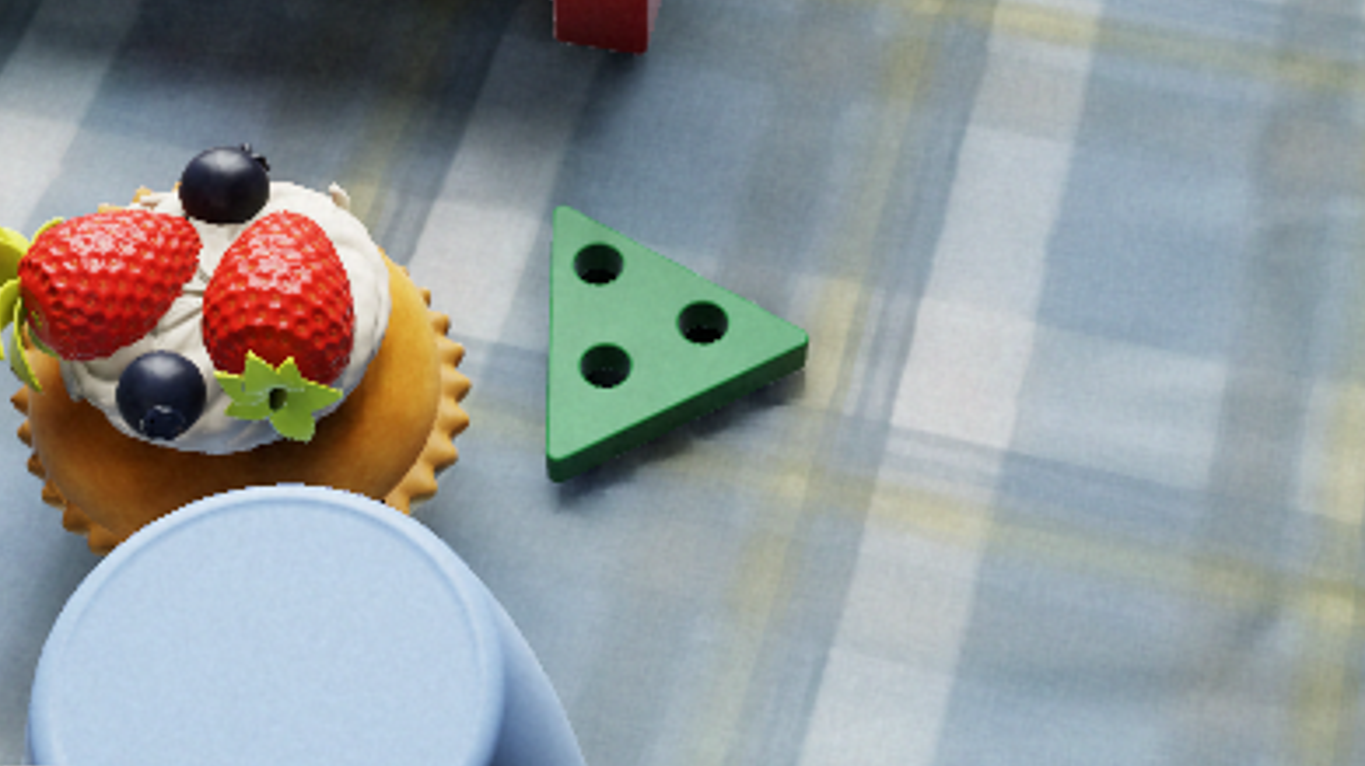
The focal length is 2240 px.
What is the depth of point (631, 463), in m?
0.379
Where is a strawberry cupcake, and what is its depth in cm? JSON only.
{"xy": [232, 344], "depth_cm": 31.1}
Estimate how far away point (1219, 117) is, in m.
0.422
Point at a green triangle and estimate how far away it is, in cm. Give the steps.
Pixel: (635, 334)
Opposite edges: (550, 344), (808, 351)
Span in the image = sqrt((808 - 550)**2 + (351 - 344)**2) = 258 px
Real span ~ 4.4 cm
Depth = focal length * real span / span in the image = 2240 * 4.4 / 258 = 38.2 cm
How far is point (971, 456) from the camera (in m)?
0.380
